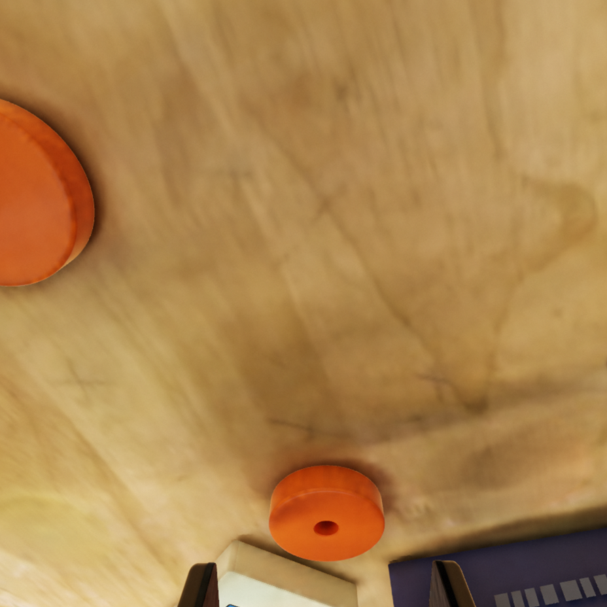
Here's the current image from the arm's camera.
the orange disc at (338, 531) distance from the spot at (174, 375): 71 mm
nearest to cam (the orange disc at (338, 531)|the spot at (384, 595)): the orange disc at (338, 531)
distance the spot at (420, 426) to the spot at (384, 595): 91 mm
camera range to the spot at (420, 426): 121 mm
the spot at (549, 76) or the spot at (116, 340) farther away: the spot at (116, 340)
the spot at (496, 408) depth: 117 mm
depth of the spot at (238, 353): 110 mm
the spot at (174, 375) z distance from camera: 114 mm
